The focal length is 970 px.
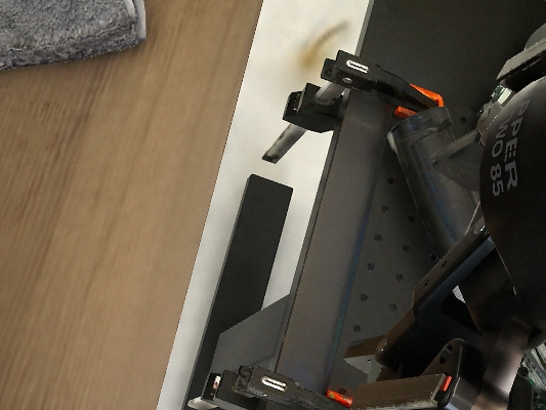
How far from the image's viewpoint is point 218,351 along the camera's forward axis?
4.507ft

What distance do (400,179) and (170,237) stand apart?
0.635 feet

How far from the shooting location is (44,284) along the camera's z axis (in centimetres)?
71.0

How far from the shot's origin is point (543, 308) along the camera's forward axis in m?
0.254

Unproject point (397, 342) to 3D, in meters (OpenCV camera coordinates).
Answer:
(0.040, 0.044, 0.310)

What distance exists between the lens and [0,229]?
0.712 metres

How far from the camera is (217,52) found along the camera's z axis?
794 mm

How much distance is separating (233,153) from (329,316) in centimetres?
80.8

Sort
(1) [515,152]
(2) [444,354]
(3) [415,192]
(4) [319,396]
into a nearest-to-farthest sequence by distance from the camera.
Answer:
(1) [515,152]
(2) [444,354]
(4) [319,396]
(3) [415,192]

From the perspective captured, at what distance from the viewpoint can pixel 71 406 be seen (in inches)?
27.28

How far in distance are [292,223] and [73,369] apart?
33.76 inches

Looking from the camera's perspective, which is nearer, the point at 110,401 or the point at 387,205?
the point at 110,401

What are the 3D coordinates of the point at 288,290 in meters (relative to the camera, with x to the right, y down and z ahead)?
(0.024, 0.133, 1.505)

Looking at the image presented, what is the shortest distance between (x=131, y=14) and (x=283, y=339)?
0.899 ft

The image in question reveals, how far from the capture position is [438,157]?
0.384 meters

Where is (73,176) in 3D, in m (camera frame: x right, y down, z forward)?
(-0.151, -0.021, 0.736)

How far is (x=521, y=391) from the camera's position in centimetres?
26.9

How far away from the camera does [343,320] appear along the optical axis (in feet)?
2.448

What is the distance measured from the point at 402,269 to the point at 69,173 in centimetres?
27.0

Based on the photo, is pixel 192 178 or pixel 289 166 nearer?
pixel 192 178

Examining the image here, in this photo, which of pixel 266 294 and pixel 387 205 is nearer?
pixel 387 205

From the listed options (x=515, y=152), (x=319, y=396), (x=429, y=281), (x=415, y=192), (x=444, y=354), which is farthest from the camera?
(x=415, y=192)

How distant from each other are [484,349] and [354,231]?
0.509m
